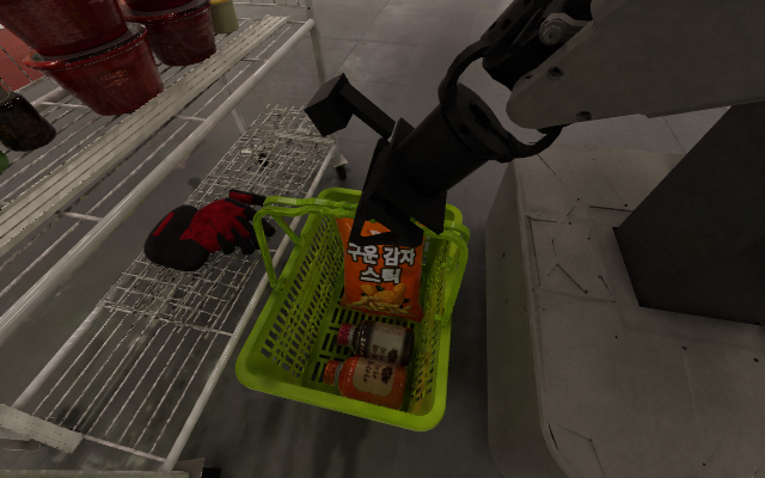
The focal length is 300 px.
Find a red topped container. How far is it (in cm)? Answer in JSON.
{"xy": [377, 339], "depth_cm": 49.8}
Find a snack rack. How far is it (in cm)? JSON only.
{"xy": [86, 249], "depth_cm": 24.1}
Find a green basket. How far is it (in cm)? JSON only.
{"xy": [332, 207], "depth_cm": 33.6}
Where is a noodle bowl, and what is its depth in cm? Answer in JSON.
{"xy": [126, 81], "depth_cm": 33.5}
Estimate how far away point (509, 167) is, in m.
0.523
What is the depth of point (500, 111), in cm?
104.7
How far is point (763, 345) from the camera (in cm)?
31.7
